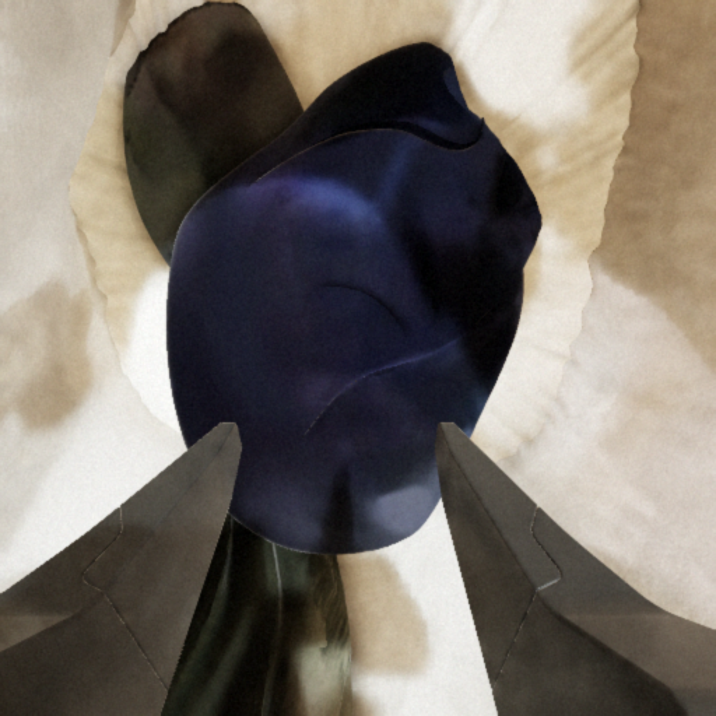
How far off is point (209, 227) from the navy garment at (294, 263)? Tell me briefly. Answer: About 6.9 cm, straight-line.
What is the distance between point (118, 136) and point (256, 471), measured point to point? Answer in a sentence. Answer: They're about 27.7 cm apart.
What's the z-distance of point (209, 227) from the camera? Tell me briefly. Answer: About 24.2 cm from the camera.
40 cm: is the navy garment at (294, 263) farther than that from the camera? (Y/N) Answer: N
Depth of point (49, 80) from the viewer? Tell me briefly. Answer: Estimated at 14.0 cm.
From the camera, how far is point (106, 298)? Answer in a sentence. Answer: The depth is 28.0 cm.
